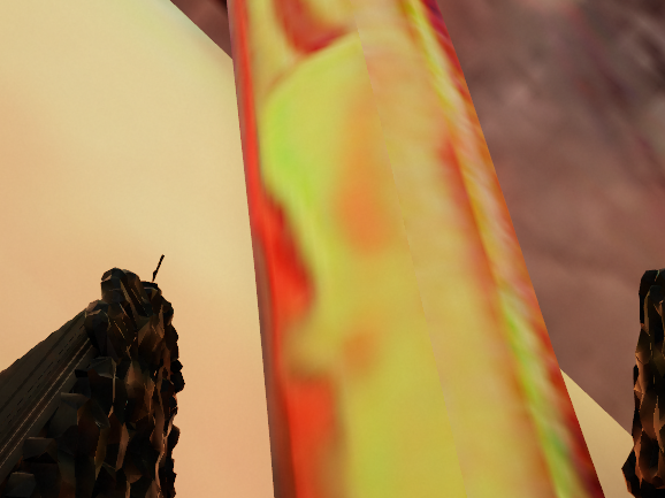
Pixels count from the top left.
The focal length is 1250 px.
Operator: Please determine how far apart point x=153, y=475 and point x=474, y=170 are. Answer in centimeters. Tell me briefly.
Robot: ~5.0 cm
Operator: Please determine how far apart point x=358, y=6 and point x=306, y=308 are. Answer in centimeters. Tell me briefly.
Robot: ~4.4 cm
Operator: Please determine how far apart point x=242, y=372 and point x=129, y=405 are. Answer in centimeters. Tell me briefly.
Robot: ~5.3 cm
